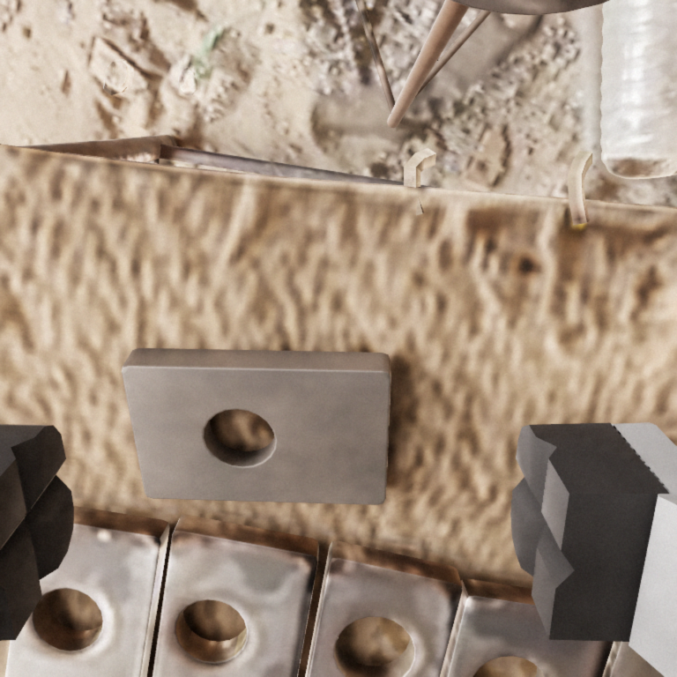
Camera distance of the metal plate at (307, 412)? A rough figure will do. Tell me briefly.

4 inches or so.

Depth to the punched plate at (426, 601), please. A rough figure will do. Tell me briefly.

About 4 inches.

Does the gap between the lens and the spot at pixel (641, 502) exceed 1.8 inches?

Yes.

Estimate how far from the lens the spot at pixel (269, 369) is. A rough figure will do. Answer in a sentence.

That's 4 inches.

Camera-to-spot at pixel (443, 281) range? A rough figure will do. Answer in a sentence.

The camera is 4 inches from the spot at pixel (443, 281).

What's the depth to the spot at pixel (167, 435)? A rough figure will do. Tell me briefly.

Approximately 4 inches.

